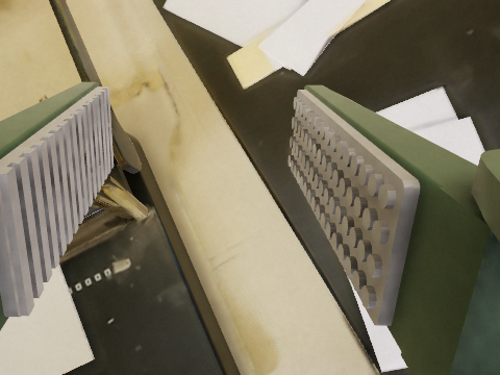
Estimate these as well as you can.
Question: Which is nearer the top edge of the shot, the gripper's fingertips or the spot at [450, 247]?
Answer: the gripper's fingertips

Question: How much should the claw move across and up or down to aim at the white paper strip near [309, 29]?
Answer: right 8.0 centimeters, up 1.4 centimeters

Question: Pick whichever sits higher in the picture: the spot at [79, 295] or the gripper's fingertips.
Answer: the gripper's fingertips

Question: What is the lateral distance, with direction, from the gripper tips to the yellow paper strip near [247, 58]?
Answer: right 3.5 centimeters

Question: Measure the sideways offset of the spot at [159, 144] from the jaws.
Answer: left 3.4 centimeters

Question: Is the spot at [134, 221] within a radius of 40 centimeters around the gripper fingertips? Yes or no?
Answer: yes

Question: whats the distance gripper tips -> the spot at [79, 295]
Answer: about 24.8 centimeters

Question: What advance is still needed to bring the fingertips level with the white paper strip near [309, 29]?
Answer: about 24.1 centimeters

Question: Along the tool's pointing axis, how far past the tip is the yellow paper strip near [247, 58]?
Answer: about 24.7 centimeters

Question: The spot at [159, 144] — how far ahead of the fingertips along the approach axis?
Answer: about 23.2 centimeters

